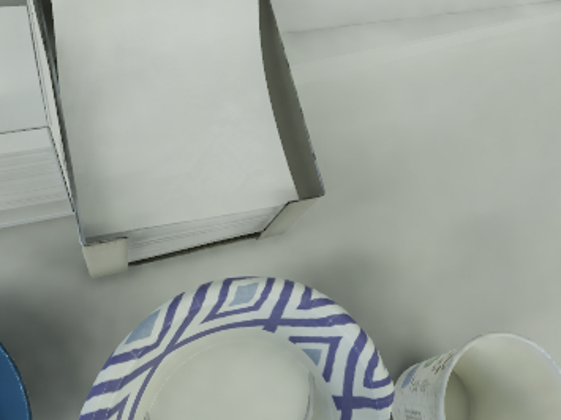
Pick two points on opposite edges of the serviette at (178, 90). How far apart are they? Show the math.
Actual size ~ 12.5 cm
Opposite edges: (63, 110), (265, 76)
Size in pixels = sqrt((265 - 63)**2 + (110 - 76)**2) = 205 px
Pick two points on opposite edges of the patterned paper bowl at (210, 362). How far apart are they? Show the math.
Actual size ~ 14.3 cm
Opposite edges: (88, 393), (394, 393)
Size in pixels = 394 - 88 = 306 px
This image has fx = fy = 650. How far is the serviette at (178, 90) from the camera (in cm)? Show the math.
Distance = focal length * actual size / size in pixels = 650 * 12.5 / 205 = 39.6 cm
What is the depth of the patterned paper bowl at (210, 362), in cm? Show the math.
Distance = focal length * actual size / size in pixels = 650 * 14.3 / 306 = 30.4 cm
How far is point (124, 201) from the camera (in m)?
0.376
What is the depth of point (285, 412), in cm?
33.9
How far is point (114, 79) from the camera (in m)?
0.399
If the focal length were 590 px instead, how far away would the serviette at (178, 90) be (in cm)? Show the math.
Distance = focal length * actual size / size in pixels = 590 * 12.5 / 205 = 36.0 cm
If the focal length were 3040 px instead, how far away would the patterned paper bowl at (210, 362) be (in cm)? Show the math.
Distance = focal length * actual size / size in pixels = 3040 * 14.3 / 306 = 142.1 cm
